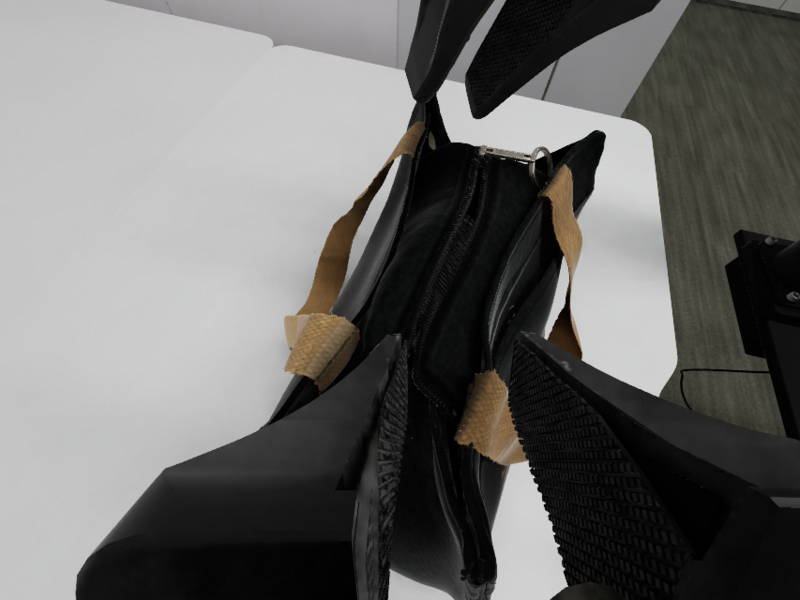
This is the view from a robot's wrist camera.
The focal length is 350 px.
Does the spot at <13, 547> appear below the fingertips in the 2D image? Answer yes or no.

Yes.

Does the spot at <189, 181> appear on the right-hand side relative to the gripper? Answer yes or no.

No.

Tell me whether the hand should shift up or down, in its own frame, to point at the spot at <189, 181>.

Up.

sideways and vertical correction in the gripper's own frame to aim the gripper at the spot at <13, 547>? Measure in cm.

Left 28.5 centimetres; down 18.8 centimetres.

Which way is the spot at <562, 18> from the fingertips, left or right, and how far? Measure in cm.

Right 3.7 centimetres.

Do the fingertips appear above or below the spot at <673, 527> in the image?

Above.

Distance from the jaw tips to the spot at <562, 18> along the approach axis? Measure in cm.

Approx. 5.3 centimetres.

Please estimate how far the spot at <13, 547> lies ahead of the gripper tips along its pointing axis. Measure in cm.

Approx. 7.8 centimetres.

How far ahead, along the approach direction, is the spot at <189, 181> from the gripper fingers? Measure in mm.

Approx. 345 millimetres.

